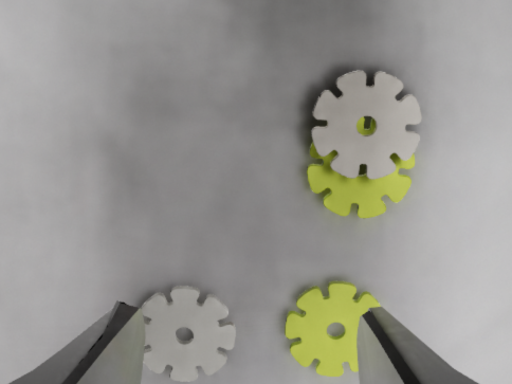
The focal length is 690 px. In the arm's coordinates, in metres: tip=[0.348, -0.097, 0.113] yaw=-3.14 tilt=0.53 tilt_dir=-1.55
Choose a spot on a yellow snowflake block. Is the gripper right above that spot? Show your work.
Yellow snowflake block: at (318, 344)
Going straight down, the gripper lands at: (253, 198)
Offset right in the picture ≈ 0.021 m
Offset up in the picture ≈ -0.047 m
Picture right, in the arm's axes = (cos(yaw), sin(yaw)) = (cos(-3.14), sin(-3.14)) = (-1.000, -0.002)
Picture up, in the arm's axes = (-sin(yaw), cos(yaw)) = (0.002, -1.000)
Move = offset right × picture right + offset up × picture up = 0.021 × (-1.000, -0.002) + (-0.047) × (0.002, -1.000) = (-0.021, 0.047) m
Target = tip + move = (0.348, -0.097) + (-0.021, 0.047) = (0.327, -0.050) m
Length of the move = √((-0.021)² + 0.047²) = 0.051 m
Lined up (within 0.02 m)? 0.051 ≥ 0.02, so no
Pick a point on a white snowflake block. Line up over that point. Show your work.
White snowflake block: at (363, 150)
Going straight down, the gripper lands at: (253, 198)
Offset right in the picture ≈ 0.032 m
Offset up in the picture ≈ 0.016 m
Picture right, in the arm's axes = (cos(yaw), sin(yaw)) = (cos(-3.14), sin(-3.14)) = (-1.000, -0.002)
Picture up, in the arm's axes = (-sin(yaw), cos(yaw)) = (0.002, -1.000)
Move = offset right × picture right + offset up × picture up = 0.032 × (-1.000, -0.002) + 0.016 × (0.002, -1.000) = (-0.032, -0.016) m
Target = tip + move = (0.348, -0.097) + (-0.032, -0.016) = (0.316, -0.113) m
Length of the move = √((-0.032)² + (-0.016)²) = 0.036 m
Lined up before moving (within 0.02 m)? 0.036 ≥ 0.02, so no
